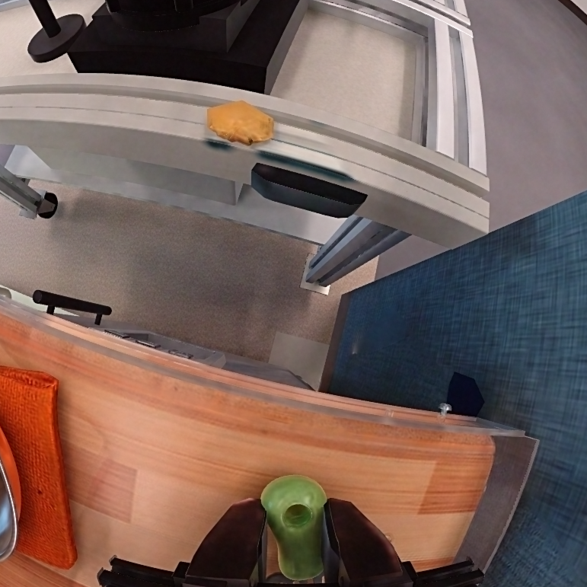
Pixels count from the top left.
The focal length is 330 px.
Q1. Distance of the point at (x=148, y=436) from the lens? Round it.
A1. 11 centimetres

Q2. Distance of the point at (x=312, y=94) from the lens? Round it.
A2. 20 centimetres

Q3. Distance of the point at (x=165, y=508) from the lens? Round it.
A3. 11 centimetres

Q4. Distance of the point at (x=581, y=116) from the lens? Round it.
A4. 97 centimetres

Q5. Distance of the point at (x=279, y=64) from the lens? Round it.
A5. 19 centimetres

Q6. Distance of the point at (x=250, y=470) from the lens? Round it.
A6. 12 centimetres

